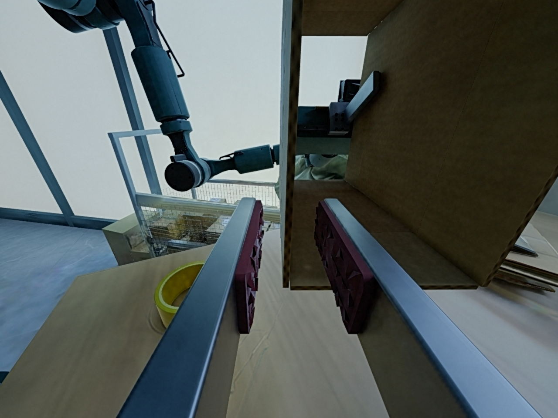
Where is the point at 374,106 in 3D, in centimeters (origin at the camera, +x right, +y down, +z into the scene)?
(9.5, -10.2, 18.4)

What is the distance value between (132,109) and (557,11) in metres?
1.767

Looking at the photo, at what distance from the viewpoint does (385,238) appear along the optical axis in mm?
122

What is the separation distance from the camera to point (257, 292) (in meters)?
0.295

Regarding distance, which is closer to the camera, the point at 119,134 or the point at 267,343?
the point at 267,343

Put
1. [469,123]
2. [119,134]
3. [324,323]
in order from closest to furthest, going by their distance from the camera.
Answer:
[469,123], [324,323], [119,134]

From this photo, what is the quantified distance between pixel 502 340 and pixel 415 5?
0.376 metres

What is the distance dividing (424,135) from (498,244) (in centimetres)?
7.6

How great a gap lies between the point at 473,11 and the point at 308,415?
0.309 m

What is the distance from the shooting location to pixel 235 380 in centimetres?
19.4

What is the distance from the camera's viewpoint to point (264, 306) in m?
0.272

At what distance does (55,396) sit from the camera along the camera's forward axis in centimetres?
18.1

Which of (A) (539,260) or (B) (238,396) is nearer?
(B) (238,396)

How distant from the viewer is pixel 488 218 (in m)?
0.084

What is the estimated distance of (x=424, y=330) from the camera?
0.024m

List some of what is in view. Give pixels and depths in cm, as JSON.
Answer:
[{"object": "grey wire mesh rack", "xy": [156, 200], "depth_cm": 95.0}]

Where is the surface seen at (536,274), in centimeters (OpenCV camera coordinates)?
(39.6, 10.0, 28.3)

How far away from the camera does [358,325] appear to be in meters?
0.039
